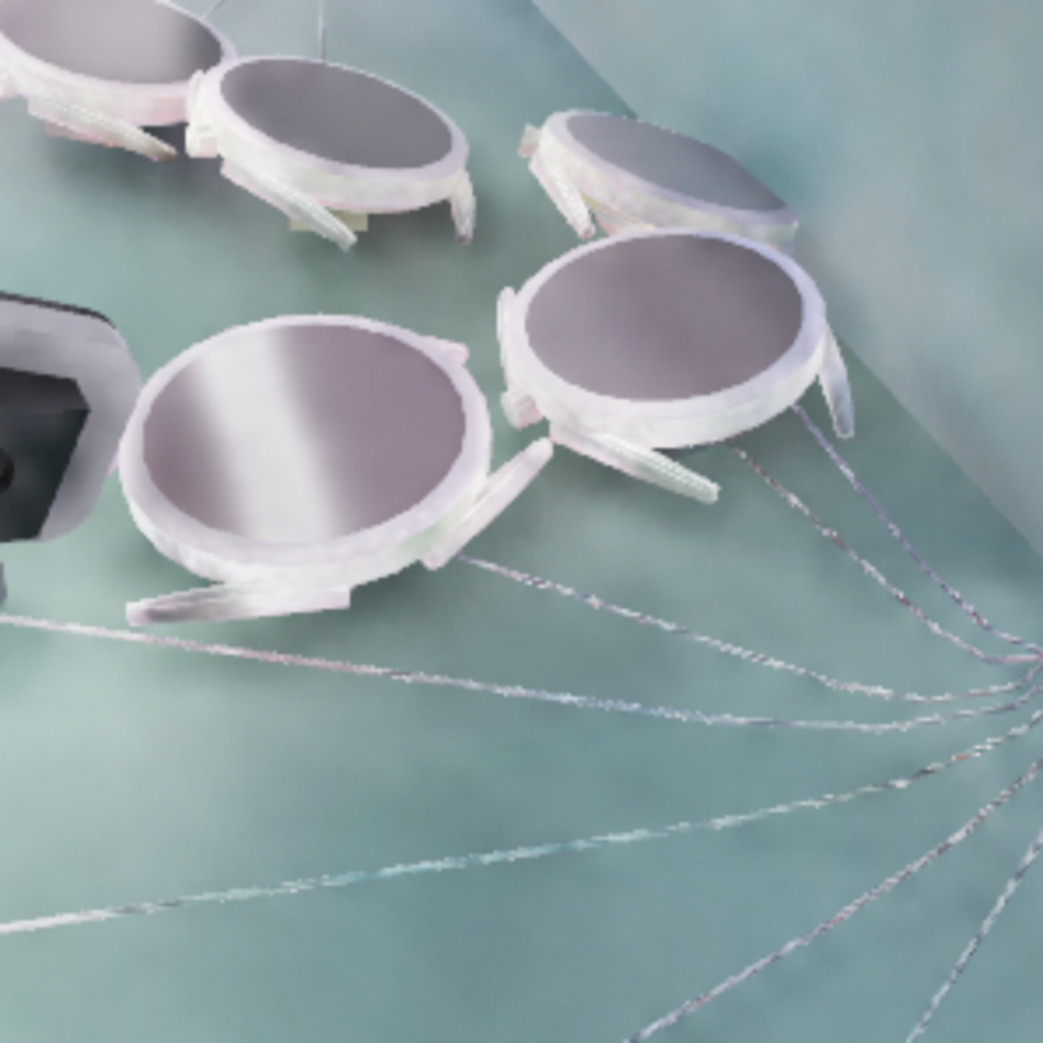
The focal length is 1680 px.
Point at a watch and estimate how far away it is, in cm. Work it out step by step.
Position in the image: (292, 449)
Opposite edges: (122, 485), (489, 441)
Size in pixels = sqrt((489 - 122)^2 + (485 - 441)^2) = 370 px
True size: about 4.5 cm
Distance from the camera = focal length * true size / size in pixels = 1680 * 4.5 / 370 = 20.4 cm
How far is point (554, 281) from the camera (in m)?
0.249
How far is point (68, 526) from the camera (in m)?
0.160
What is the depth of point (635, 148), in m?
0.282
